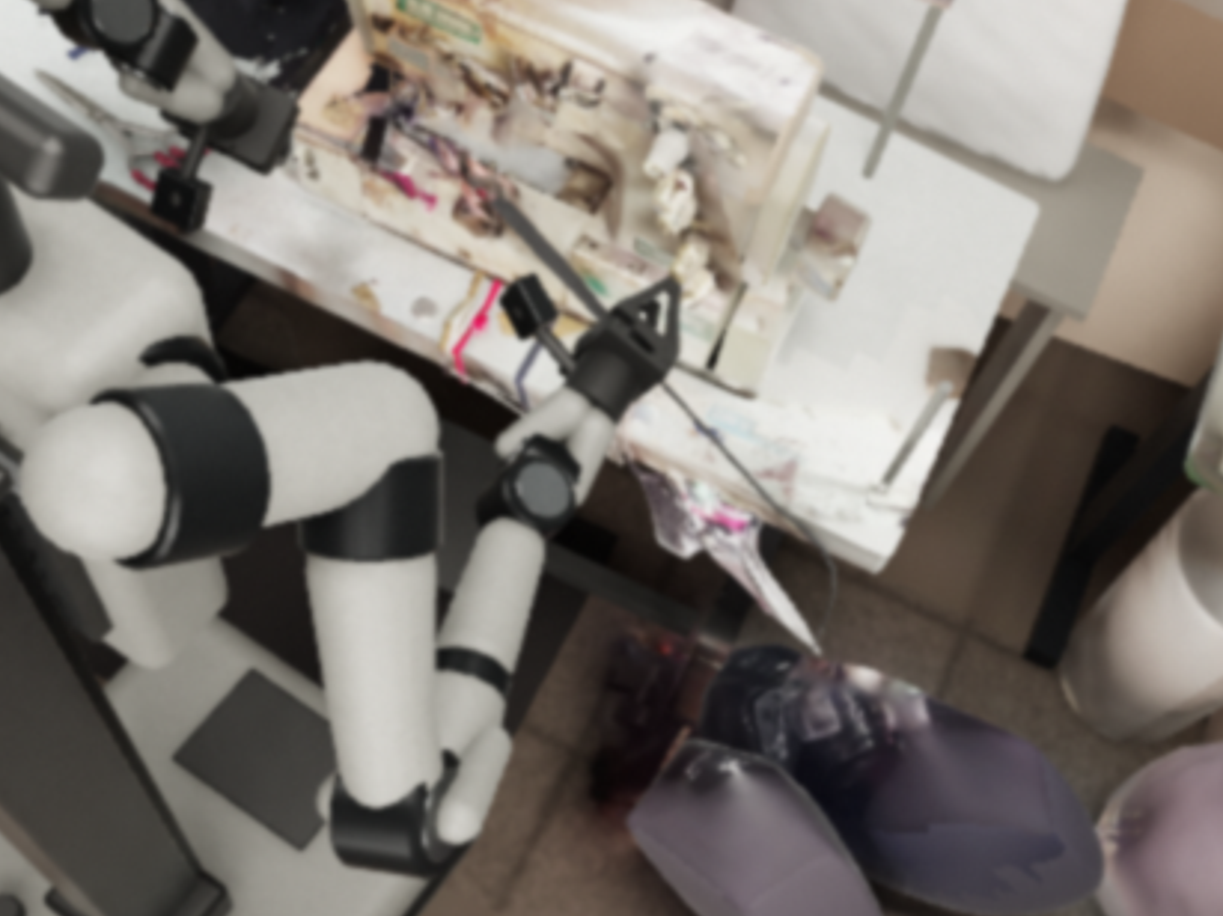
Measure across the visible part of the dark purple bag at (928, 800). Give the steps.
Actual span ≈ 55.3 cm
Opposite edges: (702, 693), (1100, 881)
Span in the image = sqrt((1100 - 702)^2 + (881 - 693)^2) = 440 px
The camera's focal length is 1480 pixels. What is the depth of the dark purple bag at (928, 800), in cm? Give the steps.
Depth = focal length * actual span / span in the image = 1480 * 55.3 / 440 = 186.0 cm
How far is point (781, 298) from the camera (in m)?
1.417
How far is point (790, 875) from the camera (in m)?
1.694
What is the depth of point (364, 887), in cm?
178.9
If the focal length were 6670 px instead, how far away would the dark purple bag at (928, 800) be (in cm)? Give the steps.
Depth = focal length * actual span / span in the image = 6670 * 55.3 / 440 = 838.3 cm
